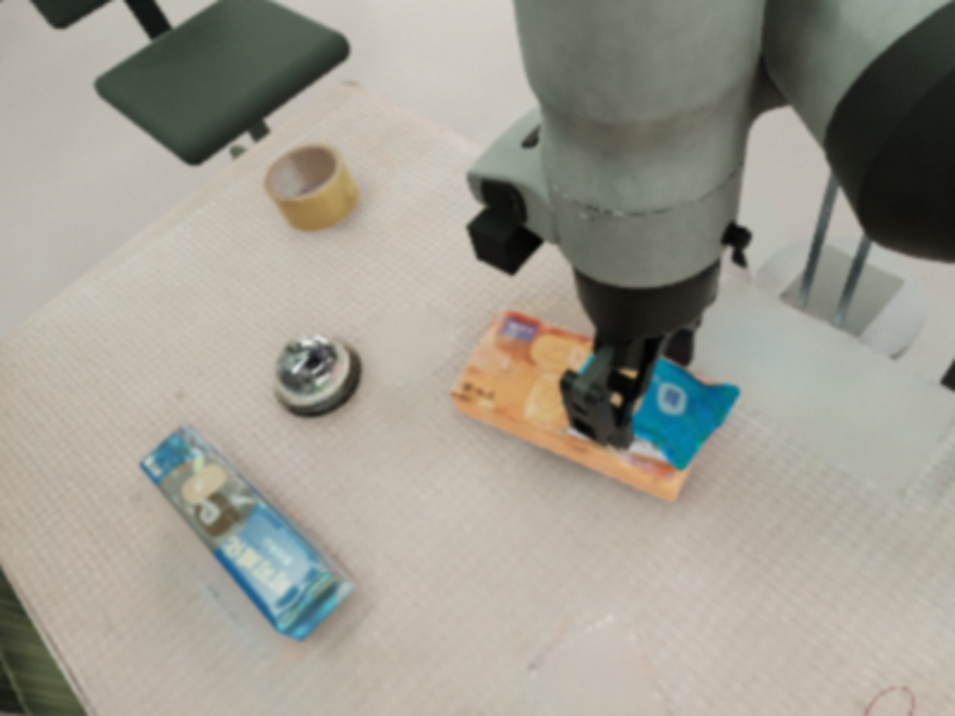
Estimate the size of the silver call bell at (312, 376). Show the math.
Physical size ≈ 7.5 cm
Edge pixels: (275, 372), (360, 382)
Size in the image = √((360 - 275)² + (382 - 372)²) = 86 px
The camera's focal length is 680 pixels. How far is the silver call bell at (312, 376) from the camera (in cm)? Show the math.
Distance = focal length · physical size / size in the image = 680 · 7.5 / 86 = 59.3 cm
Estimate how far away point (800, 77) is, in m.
0.223
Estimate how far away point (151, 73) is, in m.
1.492
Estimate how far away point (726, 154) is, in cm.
26.3
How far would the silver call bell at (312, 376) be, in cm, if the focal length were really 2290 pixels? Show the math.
Distance = focal length · physical size / size in the image = 2290 · 7.5 / 86 = 199.7 cm
